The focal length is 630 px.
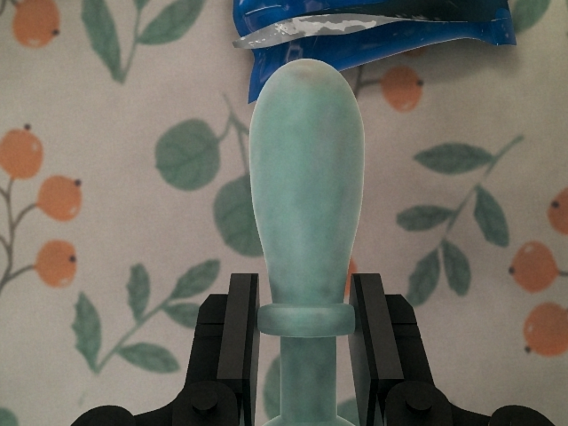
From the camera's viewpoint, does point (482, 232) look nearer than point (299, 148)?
No

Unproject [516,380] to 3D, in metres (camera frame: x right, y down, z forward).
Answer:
(0.101, 0.072, 0.273)

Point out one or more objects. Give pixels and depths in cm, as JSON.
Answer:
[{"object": "toy hammer", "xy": [305, 106], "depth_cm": 14.8}]

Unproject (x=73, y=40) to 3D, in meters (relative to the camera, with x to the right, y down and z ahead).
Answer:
(-0.095, -0.077, 0.282)

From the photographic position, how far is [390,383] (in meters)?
0.125

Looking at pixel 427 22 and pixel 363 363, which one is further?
pixel 427 22

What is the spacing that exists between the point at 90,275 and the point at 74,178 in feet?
0.143

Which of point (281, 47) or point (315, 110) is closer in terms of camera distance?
point (315, 110)

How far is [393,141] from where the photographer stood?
0.910ft

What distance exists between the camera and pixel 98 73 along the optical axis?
281mm

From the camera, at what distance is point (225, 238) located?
0.278 meters

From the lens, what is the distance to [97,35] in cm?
28.2

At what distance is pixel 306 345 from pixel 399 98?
0.524 feet

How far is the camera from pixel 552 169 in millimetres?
275

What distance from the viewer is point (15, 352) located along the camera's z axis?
27.8 cm

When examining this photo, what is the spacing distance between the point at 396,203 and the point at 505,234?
0.162ft

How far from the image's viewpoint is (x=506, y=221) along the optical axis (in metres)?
0.275

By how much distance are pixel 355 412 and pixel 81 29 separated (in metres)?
0.209
